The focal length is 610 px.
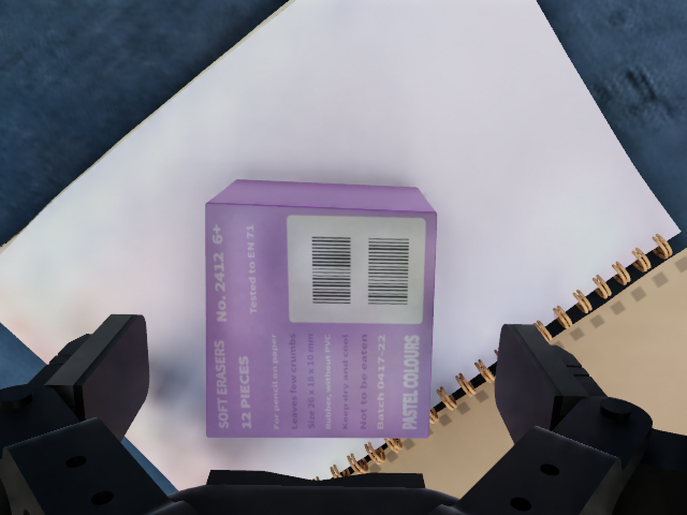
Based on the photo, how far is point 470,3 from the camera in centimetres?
18.9

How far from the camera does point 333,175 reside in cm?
20.0

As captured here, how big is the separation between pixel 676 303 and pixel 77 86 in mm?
218

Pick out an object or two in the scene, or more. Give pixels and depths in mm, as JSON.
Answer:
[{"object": "purple box", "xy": [304, 292], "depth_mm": 163}]

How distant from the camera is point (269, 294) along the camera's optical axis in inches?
6.42

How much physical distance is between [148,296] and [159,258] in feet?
0.049

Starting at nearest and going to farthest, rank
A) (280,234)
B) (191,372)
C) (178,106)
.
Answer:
(280,234) → (178,106) → (191,372)

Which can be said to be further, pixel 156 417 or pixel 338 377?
pixel 156 417

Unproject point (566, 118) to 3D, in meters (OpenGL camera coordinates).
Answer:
(0.075, 0.047, -0.204)

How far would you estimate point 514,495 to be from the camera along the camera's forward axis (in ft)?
0.247

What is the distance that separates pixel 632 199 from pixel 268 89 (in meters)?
0.129

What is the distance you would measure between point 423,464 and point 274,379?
96 millimetres

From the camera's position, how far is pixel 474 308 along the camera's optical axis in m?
0.215

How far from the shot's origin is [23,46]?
20.3cm

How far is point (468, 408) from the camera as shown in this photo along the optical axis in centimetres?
23.1

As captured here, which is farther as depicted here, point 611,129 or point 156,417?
point 156,417

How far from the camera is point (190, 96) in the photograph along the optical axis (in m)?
0.190

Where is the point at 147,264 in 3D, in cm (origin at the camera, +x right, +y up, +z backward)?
(-6.6, -0.2, -20.7)
